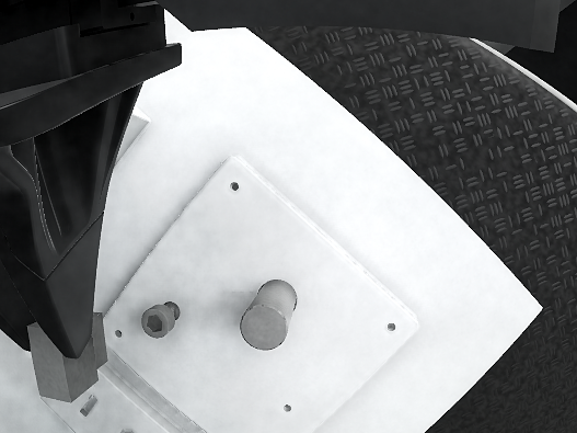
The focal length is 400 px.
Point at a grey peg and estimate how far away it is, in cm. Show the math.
Position in the image: (266, 316)
Endpoints: (248, 307), (290, 321)
Apparent size = sqrt((290 - 248)^2 + (321 - 307)^2) = 44 px
Actual size ≈ 1.5 cm
Distance = focal length * actual size / apparent size = 400 * 1.5 / 44 = 13.6 cm
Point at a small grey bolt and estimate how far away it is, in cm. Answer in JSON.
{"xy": [163, 321], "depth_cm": 15.0}
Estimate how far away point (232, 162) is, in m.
0.160
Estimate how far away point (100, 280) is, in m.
0.175
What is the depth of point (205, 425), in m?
0.175
